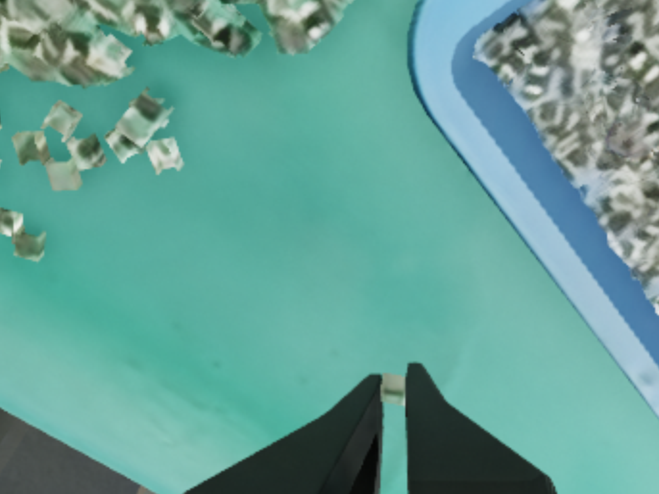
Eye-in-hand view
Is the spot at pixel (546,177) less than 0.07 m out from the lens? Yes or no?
No

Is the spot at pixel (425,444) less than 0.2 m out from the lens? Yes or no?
Yes

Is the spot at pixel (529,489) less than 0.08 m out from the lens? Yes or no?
No

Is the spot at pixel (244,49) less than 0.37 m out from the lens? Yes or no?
Yes

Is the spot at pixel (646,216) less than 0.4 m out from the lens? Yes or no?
Yes

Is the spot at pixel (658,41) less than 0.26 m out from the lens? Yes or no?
Yes

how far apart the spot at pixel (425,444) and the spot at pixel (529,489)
0.021 m

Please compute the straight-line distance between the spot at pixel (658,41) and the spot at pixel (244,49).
0.086 m

